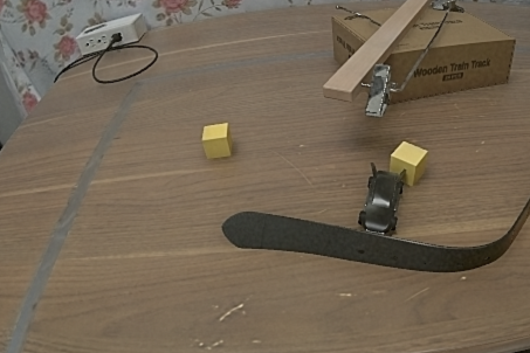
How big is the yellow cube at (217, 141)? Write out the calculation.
Real size: about 3.5 cm
Endpoints: (215, 125), (219, 157)
Size in the image = sqrt((219 - 215)^2 + (157 - 125)^2) = 32 px
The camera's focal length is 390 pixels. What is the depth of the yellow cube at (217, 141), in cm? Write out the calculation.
Distance from the camera = focal length * real size / size in the image = 390 * 3.5 / 32 = 42.7 cm
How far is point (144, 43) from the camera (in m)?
0.71
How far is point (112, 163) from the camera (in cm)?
43.1
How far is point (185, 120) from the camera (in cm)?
46.8
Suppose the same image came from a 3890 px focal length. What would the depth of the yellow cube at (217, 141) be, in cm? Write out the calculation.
Distance from the camera = focal length * real size / size in the image = 3890 * 3.5 / 32 = 425.5 cm
